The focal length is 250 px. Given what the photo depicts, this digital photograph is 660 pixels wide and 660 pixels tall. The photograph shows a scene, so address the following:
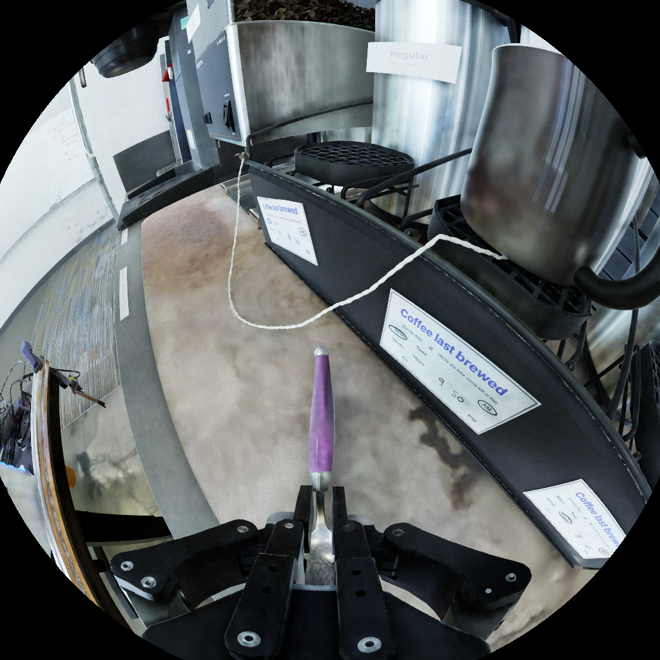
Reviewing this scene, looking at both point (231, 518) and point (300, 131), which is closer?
point (231, 518)

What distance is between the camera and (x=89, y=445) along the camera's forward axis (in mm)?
814

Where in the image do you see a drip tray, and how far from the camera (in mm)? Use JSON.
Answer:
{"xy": [349, 174], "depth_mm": 163}

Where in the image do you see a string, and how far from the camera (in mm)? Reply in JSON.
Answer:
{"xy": [485, 252], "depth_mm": 89}

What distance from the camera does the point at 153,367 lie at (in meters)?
0.189

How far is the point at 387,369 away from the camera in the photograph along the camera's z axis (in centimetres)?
18.5

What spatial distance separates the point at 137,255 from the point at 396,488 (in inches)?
17.61

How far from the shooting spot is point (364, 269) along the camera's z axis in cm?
14.5

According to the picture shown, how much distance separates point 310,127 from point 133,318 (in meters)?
0.311

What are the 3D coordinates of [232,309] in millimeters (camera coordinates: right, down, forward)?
(-92, -19, 222)

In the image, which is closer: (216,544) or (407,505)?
(216,544)

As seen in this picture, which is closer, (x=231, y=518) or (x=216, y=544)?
(x=216, y=544)

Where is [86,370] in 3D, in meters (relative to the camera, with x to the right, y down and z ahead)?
(-1.645, 0.276, 1.085)

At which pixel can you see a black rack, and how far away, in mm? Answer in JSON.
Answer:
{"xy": [463, 336], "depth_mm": 104}

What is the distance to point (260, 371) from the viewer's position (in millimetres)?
185

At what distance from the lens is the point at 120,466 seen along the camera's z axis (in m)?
0.788

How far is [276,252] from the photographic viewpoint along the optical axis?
0.267 meters

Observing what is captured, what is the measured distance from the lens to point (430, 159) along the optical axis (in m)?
0.205

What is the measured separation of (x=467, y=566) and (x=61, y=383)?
0.633 meters

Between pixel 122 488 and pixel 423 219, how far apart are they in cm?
150.5
